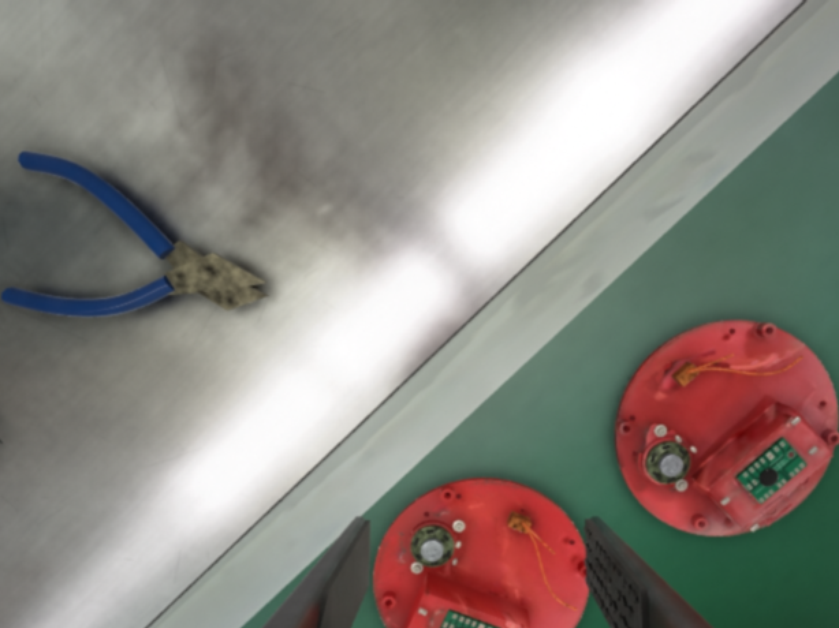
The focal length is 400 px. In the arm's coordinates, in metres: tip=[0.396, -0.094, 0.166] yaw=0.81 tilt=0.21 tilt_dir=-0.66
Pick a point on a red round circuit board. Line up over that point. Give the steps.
Red round circuit board: at (733, 402)
Spot straight below the gripper: (470, 461)
Error right in the image ≈ 0.147 m
Error up in the image ≈ 0.037 m
Image right, in the arm's axes = (cos(yaw), sin(yaw)) = (cos(0.81), sin(0.81)) = (0.689, 0.724)
Image up, in the arm's axes = (-sin(yaw), cos(yaw)) = (-0.724, 0.689)
Move = error right × image right + error up × image up = 0.147 × (0.689, 0.724) + 0.037 × (-0.724, 0.689) = (0.074, 0.132) m
Target = tip + move = (0.396, -0.094) + (0.074, 0.132) = (0.470, 0.038) m
Length of the move = √(0.074² + 0.132²) = 0.151 m
Lined up already (within 0.02 m)? 0.151 ≥ 0.02, so no
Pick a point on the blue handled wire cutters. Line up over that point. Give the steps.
Blue handled wire cutters: at (223, 290)
Spot straight below the gripper: (470, 461)
Error right in the image ≈ -0.127 m
Error up in the image ≈ 0.099 m
Image right, in the arm's axes = (cos(yaw), sin(yaw)) = (cos(0.81), sin(0.81)) = (0.689, 0.724)
Image up, in the arm's axes = (-sin(yaw), cos(yaw)) = (-0.724, 0.689)
Move = error right × image right + error up × image up = -0.127 × (0.689, 0.724) + 0.099 × (-0.724, 0.689) = (-0.159, -0.024) m
Target = tip + move = (0.396, -0.094) + (-0.159, -0.024) = (0.237, -0.118) m
Length of the move = √((-0.159)² + (-0.024)²) = 0.161 m
Lined up already (within 0.02 m)? 0.161 ≥ 0.02, so no
